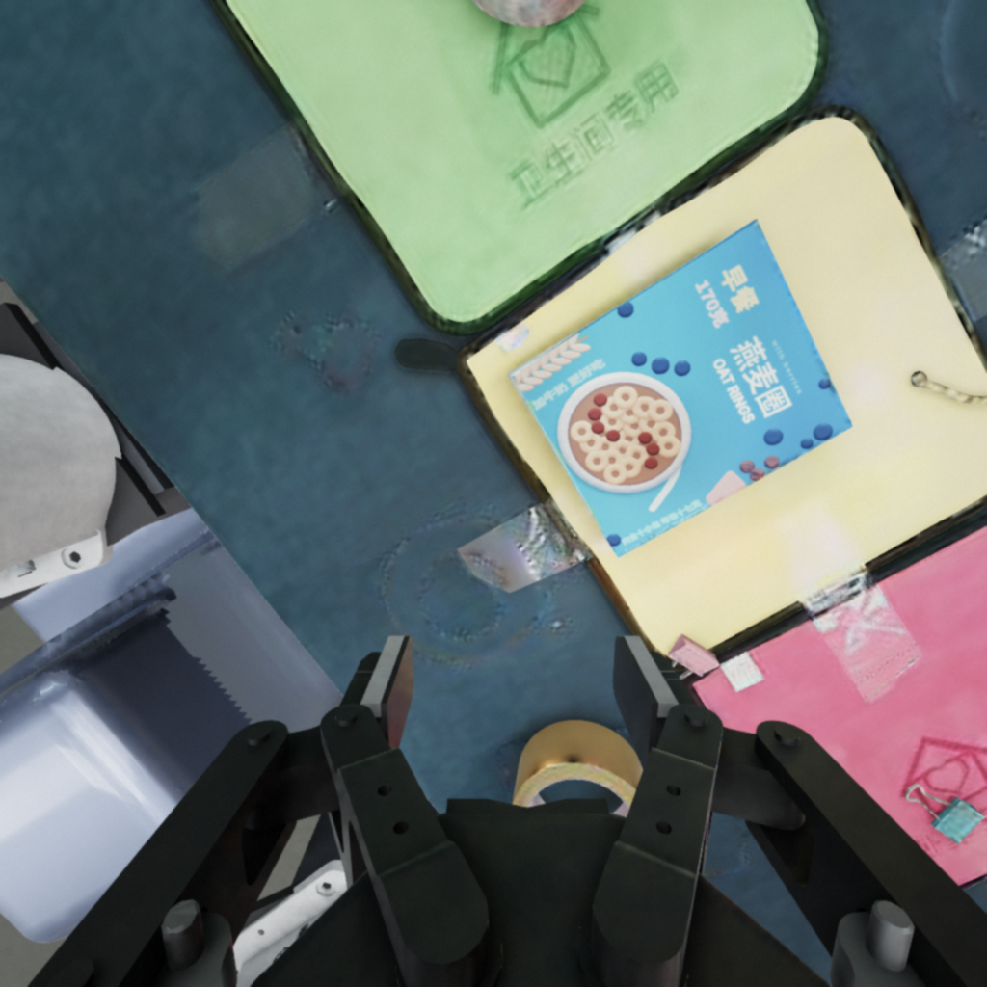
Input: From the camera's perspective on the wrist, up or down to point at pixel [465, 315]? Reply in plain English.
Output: In the picture, up.
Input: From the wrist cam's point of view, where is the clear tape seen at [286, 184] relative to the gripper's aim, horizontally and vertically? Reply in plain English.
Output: You'd go 0.141 meters left and 0.212 meters up.
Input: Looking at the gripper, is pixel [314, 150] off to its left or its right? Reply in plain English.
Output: Left, no doubt.
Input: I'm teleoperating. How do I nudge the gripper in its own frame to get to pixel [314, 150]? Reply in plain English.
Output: The gripper should go 0.120 meters left, 0.230 meters up and 0.215 meters forward.
